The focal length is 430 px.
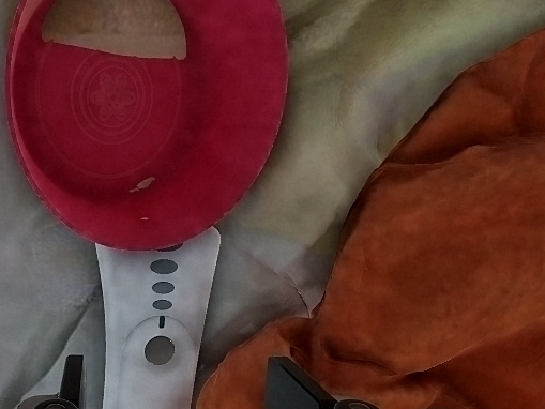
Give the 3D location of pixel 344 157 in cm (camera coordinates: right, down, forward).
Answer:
(2.5, -1.9, 23.3)

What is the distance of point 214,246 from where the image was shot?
21.3 cm

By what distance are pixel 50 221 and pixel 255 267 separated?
11.1 cm

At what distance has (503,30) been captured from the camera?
10.78 inches

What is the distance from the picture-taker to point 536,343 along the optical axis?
23.8 cm

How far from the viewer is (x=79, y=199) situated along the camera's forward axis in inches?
7.39

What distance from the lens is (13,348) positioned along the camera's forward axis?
182 mm

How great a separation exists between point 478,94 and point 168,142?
136 millimetres

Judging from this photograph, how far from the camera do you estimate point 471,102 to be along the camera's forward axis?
246mm

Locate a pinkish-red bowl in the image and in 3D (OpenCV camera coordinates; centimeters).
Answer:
(76, 106), at (-8.9, -4.5, 18.6)

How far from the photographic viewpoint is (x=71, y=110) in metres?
0.184

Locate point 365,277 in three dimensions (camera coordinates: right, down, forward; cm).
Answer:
(3.4, 3.4, 21.2)

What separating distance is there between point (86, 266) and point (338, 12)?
0.539 ft

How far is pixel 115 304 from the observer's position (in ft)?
0.610
